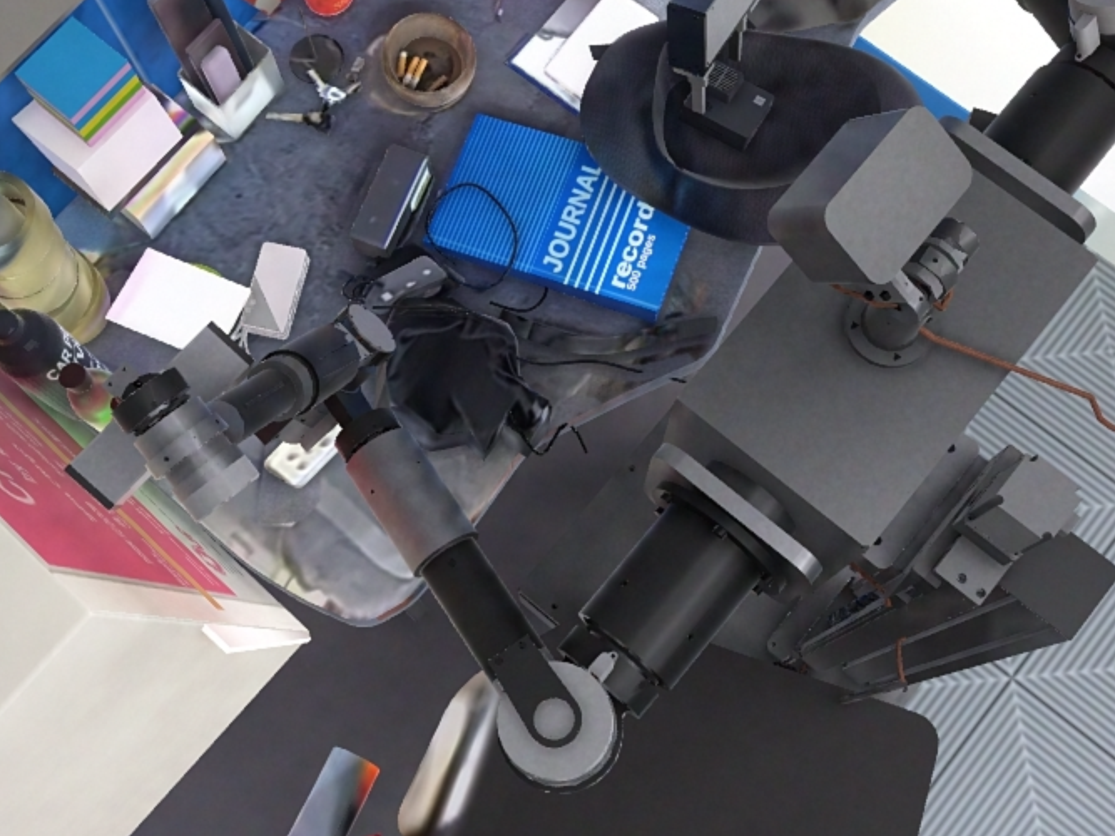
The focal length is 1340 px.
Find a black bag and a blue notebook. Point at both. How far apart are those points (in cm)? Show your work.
Black bag: pixel (478, 383), depth ~ 149.1 cm
Blue notebook: pixel (572, 243), depth ~ 154.8 cm
Gap across the image ~ 19.5 cm
Depth gap = 154.8 - 149.1 = 5.7 cm
Distance = sqrt(gap across the image**2 + depth gap**2) = sqrt(19.5**2 + 5.7**2) = 20.3 cm
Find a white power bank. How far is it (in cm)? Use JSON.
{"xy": [276, 285], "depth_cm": 155.1}
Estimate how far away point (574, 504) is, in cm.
240.3
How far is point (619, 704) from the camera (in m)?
1.039
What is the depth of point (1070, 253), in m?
1.037
